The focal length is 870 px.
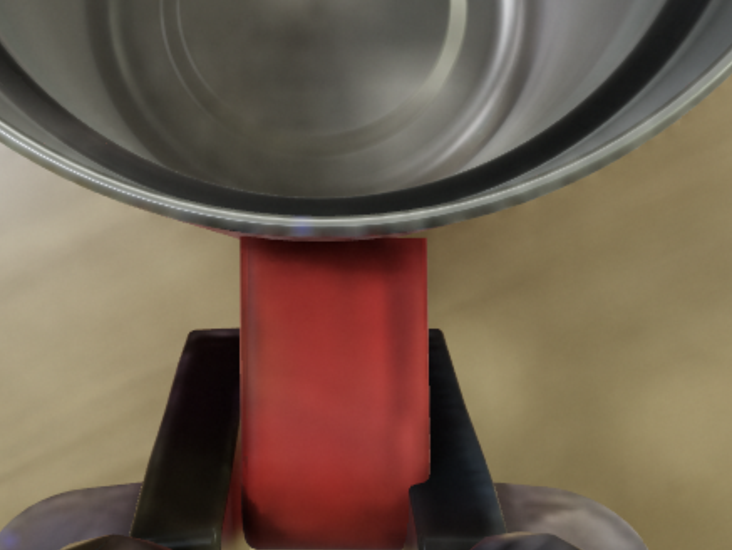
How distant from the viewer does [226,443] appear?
0.257 feet

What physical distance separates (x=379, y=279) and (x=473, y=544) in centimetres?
2.2

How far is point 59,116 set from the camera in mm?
76

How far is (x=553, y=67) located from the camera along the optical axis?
0.12 meters

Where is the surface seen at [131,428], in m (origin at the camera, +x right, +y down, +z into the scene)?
(-0.042, 0.027, 0.154)

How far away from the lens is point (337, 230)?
6.0 centimetres

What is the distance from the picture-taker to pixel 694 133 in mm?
160

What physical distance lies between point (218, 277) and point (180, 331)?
1.2cm

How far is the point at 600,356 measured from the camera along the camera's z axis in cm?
16.0

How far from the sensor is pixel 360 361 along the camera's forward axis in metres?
0.07

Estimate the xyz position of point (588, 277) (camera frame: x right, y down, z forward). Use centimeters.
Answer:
(3.9, 0.0, 15.9)

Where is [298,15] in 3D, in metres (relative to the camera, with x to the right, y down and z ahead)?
(-0.012, -0.044, 0.144)

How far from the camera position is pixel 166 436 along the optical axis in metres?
0.08

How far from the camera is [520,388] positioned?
0.16 m
